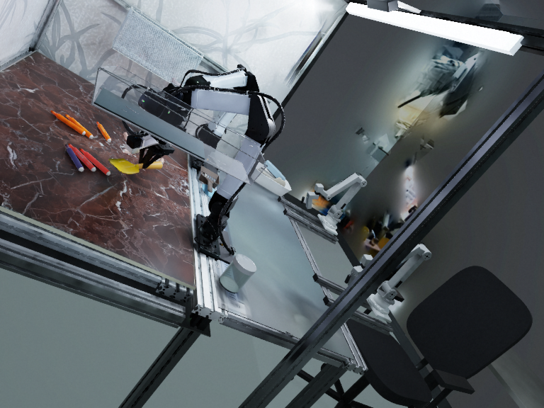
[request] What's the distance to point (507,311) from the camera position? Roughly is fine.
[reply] around 2.0 metres
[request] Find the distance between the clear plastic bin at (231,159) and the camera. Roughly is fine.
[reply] around 0.8 metres
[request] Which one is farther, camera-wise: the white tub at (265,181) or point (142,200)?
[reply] the white tub at (265,181)
